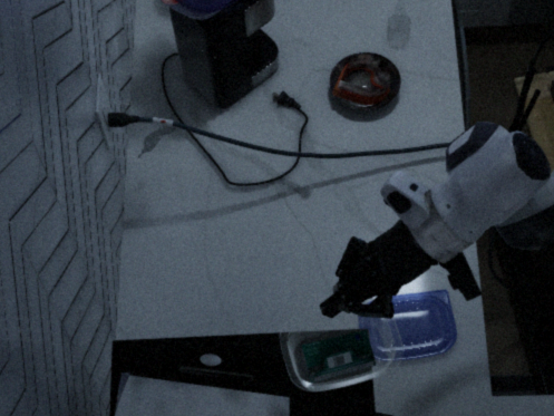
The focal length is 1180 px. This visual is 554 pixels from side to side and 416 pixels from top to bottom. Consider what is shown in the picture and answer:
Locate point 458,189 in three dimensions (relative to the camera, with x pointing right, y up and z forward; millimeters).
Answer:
(223, 23, 1469)

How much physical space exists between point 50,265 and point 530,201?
635 millimetres

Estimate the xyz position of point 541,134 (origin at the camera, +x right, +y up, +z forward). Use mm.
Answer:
(538, 150, 2439)

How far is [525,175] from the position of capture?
1.436 m

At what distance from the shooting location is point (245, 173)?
2.206m

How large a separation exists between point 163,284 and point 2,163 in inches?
30.75

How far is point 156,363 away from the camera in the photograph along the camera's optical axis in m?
1.655

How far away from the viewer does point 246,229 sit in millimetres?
2148

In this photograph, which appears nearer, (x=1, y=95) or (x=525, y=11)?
(x=1, y=95)

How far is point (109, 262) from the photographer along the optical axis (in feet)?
6.632

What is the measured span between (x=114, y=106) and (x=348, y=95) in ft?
1.449

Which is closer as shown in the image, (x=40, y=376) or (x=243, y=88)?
(x=40, y=376)

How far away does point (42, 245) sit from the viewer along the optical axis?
5.039 feet

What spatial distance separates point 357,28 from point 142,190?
0.545 metres

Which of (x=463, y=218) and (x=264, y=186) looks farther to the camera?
(x=264, y=186)

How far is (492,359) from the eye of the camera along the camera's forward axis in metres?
2.975

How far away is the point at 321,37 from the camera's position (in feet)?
7.710

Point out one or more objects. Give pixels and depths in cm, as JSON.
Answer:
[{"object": "green pack", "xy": [316, 355], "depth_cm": 163.1}, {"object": "dark cable", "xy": [333, 155], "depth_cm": 214.3}]
